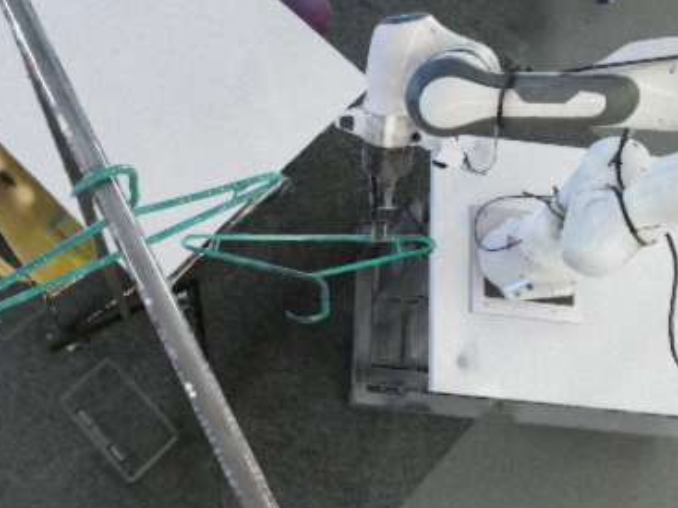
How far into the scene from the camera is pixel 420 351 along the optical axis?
6.618ft

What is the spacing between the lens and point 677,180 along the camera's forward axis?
1.060 m

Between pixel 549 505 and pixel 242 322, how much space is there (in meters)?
1.132

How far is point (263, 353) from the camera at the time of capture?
211.1cm

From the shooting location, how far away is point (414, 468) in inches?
83.85

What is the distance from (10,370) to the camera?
1.893 metres

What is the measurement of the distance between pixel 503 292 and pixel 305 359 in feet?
2.722

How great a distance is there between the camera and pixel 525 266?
141.0 cm

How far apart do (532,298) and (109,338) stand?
1256mm

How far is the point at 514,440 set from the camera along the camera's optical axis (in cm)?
223.8

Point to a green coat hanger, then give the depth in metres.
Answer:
(246, 183), 0.725 metres

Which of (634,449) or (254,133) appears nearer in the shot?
(254,133)

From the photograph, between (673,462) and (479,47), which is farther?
(673,462)

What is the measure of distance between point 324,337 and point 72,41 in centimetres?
120.1

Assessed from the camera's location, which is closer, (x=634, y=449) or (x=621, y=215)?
(x=621, y=215)

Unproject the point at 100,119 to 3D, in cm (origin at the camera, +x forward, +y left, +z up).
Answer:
(143.2, 54.4, 31.1)

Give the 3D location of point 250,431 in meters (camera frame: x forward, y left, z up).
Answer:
(2.031, 0.280, -0.561)

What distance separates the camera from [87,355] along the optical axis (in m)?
1.967
